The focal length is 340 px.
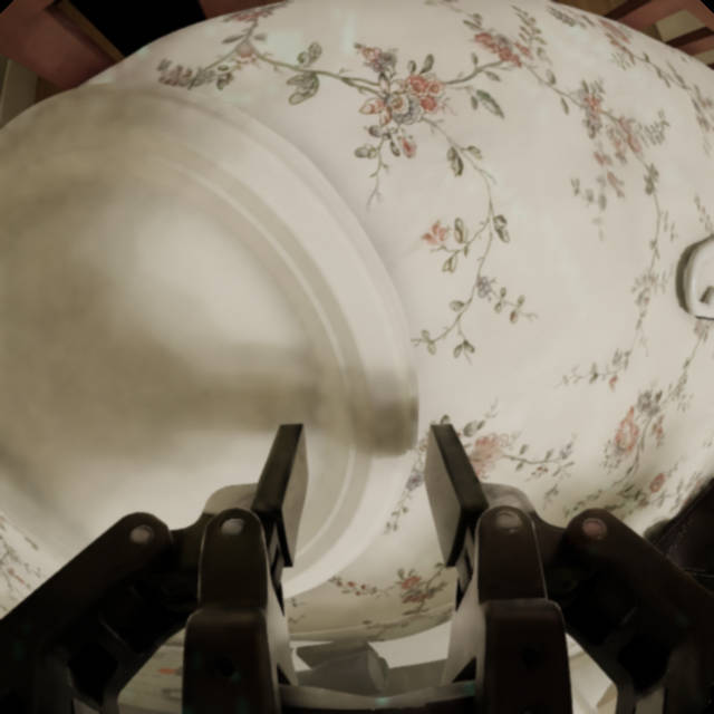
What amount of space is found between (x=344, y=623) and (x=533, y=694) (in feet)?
0.794

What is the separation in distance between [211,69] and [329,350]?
0.416 feet

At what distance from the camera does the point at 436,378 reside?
138mm

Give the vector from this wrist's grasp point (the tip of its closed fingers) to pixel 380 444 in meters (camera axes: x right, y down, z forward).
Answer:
(0.005, 0.001, 0.009)

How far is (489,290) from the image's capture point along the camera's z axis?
12.8cm

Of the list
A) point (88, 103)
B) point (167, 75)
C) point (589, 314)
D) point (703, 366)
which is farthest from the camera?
point (703, 366)

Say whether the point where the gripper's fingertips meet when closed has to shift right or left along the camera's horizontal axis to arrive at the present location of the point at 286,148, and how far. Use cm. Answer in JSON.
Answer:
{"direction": "left", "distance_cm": 2.2}

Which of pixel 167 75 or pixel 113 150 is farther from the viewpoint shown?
pixel 167 75

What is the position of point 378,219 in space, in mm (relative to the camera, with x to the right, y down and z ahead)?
(7, -47, 110)

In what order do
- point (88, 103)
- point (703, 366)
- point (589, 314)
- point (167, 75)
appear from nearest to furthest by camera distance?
point (88, 103), point (167, 75), point (589, 314), point (703, 366)

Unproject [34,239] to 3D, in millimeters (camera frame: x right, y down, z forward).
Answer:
(-126, -46, 85)

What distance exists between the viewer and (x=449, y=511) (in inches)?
2.84

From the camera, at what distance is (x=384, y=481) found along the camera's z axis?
0.119 meters

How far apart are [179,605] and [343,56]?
179mm

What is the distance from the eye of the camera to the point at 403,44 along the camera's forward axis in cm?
9.8

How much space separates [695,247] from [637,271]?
7.5 centimetres

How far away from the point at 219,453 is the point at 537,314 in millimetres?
145

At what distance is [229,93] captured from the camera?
0.313 ft

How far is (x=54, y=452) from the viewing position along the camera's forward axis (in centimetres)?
11.8

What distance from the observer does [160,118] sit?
0.066 meters

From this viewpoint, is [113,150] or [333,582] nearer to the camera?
[113,150]

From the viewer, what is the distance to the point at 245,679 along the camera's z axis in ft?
0.085

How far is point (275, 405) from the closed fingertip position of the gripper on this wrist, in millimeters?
40

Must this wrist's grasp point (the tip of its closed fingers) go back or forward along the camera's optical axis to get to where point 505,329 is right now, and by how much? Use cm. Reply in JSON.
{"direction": "forward", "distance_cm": 3.0}

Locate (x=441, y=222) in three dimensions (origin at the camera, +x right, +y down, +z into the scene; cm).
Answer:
(3.0, -4.9, 11.4)

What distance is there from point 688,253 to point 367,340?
215mm

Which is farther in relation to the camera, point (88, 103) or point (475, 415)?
point (475, 415)
